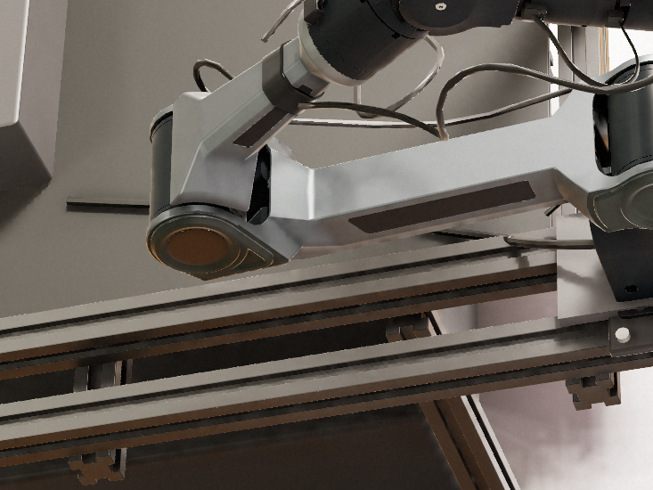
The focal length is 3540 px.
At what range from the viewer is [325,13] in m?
2.047

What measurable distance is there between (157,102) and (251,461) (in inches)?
12.15

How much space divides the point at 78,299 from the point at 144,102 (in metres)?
0.170

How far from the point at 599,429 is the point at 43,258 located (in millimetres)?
521

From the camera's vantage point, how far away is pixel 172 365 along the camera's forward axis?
2704mm

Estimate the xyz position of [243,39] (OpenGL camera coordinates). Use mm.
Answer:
(-59, 146, -2523)

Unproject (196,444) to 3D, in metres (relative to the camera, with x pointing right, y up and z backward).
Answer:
(-0.097, -0.149, -2.653)

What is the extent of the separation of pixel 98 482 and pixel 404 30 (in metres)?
0.757

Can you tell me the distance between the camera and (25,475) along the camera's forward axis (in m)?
2.685

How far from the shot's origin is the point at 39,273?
2449mm

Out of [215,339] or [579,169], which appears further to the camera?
[215,339]

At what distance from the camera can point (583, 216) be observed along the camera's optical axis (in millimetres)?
2288

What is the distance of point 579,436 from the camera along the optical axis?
2751mm

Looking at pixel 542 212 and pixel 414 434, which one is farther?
pixel 414 434

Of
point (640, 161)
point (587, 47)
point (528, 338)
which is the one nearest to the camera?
point (640, 161)

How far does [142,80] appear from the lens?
8.296 ft

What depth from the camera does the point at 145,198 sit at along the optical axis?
2.461m

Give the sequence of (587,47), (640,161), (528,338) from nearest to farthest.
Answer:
1. (640,161)
2. (528,338)
3. (587,47)

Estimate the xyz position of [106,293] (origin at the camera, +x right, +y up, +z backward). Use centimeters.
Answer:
(-15.0, -3.3, -242.0)

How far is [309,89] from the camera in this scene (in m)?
2.087

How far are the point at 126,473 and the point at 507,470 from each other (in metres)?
0.312

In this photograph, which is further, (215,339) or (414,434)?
(414,434)

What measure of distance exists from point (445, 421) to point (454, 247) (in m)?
0.185
